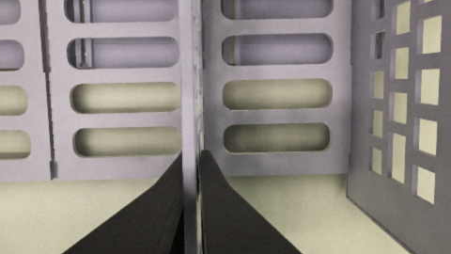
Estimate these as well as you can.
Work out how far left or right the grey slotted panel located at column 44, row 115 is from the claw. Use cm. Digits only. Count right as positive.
-8.0
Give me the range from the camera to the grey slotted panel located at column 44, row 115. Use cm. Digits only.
17.7
